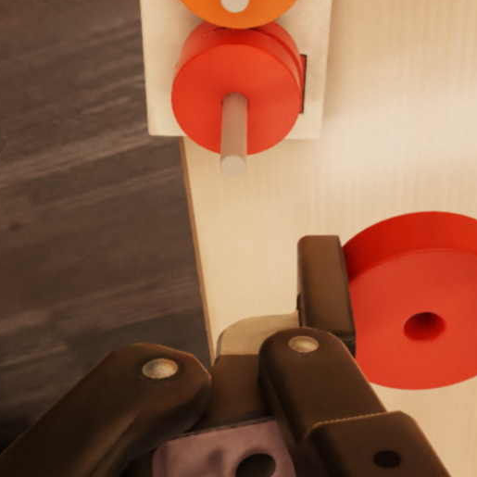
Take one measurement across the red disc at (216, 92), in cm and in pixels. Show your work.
Physical size ≈ 3.6 cm
Edges: (171, 92), (300, 92)
Size in pixels = 300 - 171 = 129 px
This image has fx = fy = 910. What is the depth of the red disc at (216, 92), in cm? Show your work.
Depth = focal length · physical size / size in pixels = 910 · 3.6 / 129 = 25.4 cm
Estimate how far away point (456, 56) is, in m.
0.29
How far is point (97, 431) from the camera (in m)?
0.10
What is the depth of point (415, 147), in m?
0.31
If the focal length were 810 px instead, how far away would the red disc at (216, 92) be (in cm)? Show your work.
Depth = focal length · physical size / size in pixels = 810 · 3.6 / 129 = 22.6 cm
